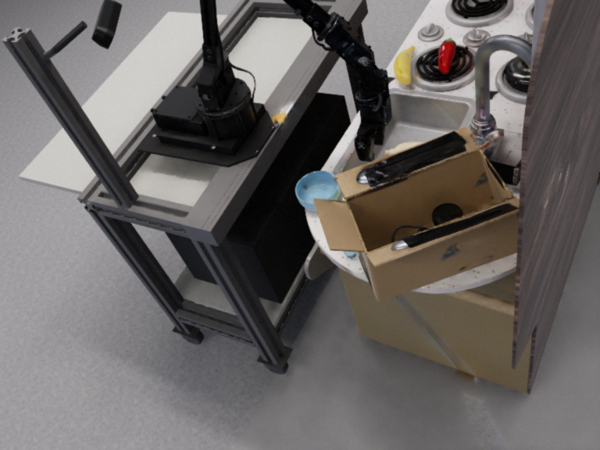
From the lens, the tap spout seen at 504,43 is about 85.6cm away.
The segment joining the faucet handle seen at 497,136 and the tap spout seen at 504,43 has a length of 14.7cm.
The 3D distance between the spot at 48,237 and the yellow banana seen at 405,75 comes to 135.1cm.
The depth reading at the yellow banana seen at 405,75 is 118.4cm.
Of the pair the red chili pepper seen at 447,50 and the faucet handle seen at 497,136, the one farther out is the red chili pepper.
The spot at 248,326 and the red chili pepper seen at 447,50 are 68.5cm apart.
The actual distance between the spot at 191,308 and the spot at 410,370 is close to 52.8cm.
